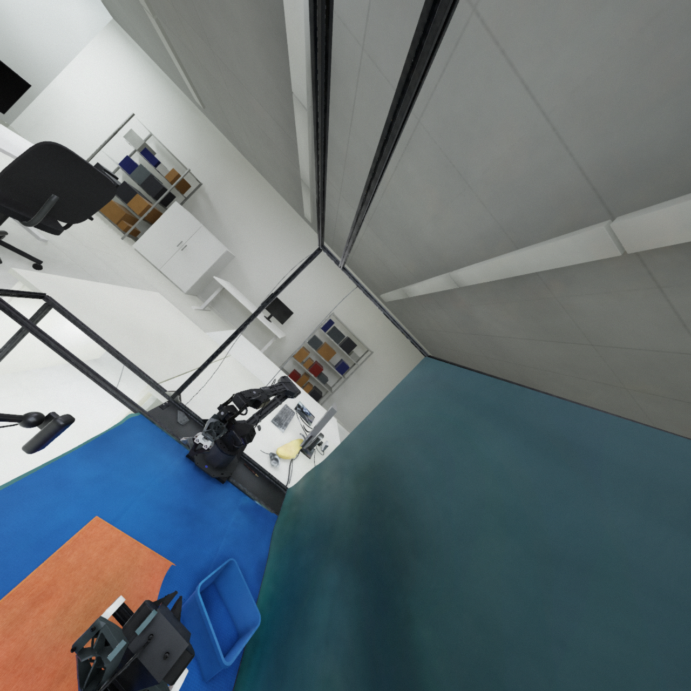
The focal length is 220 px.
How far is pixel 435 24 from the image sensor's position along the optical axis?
0.182 metres

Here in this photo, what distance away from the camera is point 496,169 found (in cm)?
125.0

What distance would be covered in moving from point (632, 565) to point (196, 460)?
112.3 centimetres

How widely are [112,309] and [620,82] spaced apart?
2.417 metres

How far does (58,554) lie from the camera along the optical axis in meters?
0.479

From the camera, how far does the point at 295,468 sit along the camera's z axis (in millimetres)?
1399

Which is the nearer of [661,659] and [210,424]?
[661,659]

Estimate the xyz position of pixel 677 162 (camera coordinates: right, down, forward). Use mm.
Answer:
(1192, -657, 795)

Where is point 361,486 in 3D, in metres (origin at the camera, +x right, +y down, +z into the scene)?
(0.055, 0.489, 0.768)

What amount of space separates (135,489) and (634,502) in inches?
44.17

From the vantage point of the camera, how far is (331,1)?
0.789ft

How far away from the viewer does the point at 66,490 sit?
0.562m

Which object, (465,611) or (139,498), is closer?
(465,611)

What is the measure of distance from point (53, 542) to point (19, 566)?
51 mm

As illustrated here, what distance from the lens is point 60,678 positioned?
383mm

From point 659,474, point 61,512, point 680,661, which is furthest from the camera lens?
point 61,512

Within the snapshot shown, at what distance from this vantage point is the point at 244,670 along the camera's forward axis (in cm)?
53.5
